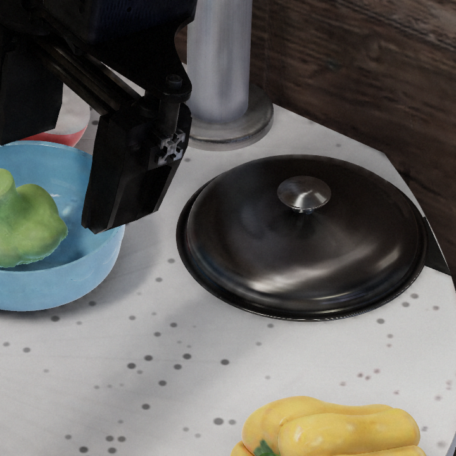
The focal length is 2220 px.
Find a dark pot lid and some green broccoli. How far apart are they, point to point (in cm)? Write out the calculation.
Dark pot lid: pixel (367, 233), depth ≈ 82.5 cm
Green broccoli: pixel (25, 219), depth ≈ 81.2 cm
Offset across the image ≈ 12.7 cm
Depth offset = 82.5 − 81.2 = 1.3 cm
Distance = √(offset across the image² + depth offset²) = √(12.7² + 1.3²) = 12.8 cm
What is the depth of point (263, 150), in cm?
88.3
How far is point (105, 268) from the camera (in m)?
0.811
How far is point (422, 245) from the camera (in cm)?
83.5
